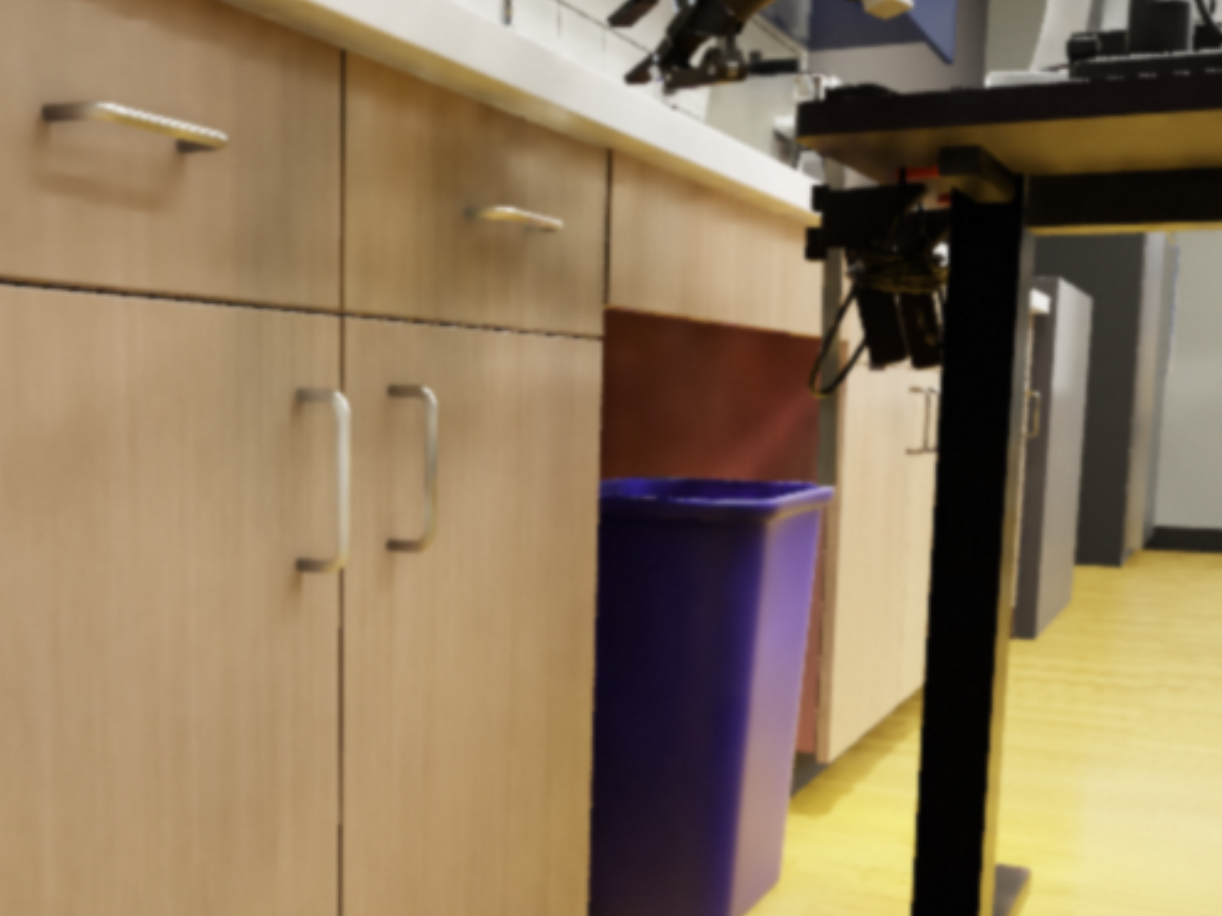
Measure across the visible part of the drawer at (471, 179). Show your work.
Real size: about 15.7 cm
Edges: (468, 325), (474, 99)
Size in the image = sqrt((474 - 468)^2 + (325 - 99)^2) = 226 px
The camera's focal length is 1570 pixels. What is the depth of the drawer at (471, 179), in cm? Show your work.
Depth = focal length * real size / size in the image = 1570 * 15.7 / 226 = 109.1 cm
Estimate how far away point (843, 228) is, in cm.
132.2
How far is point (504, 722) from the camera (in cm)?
123.2
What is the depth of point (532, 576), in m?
1.258
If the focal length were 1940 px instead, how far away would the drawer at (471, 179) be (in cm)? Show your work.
Depth = focal length * real size / size in the image = 1940 * 15.7 / 226 = 134.8 cm
